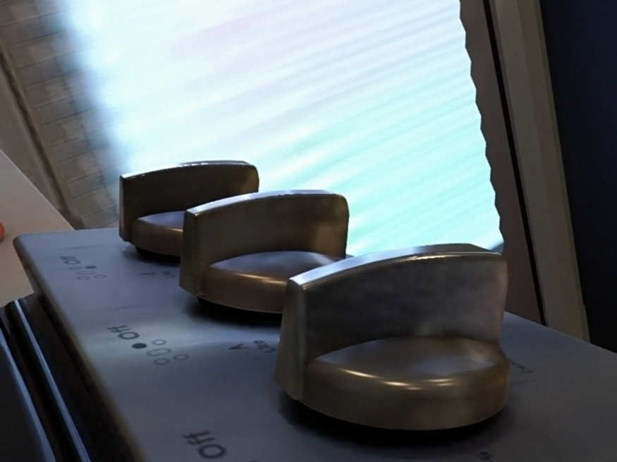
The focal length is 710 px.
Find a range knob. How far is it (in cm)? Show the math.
Location: (392, 313)
Edge pixels: (389, 249), (393, 444)
Size in pixels = √((393 - 389)² + (444 - 249)²) = 195 px
Actual size ≈ 4.1 cm
Depth = focal length × actual size / size in pixels = 710 × 4.1 / 195 = 14.9 cm
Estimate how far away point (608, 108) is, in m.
1.327
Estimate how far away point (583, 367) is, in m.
0.191
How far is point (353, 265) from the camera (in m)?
0.151
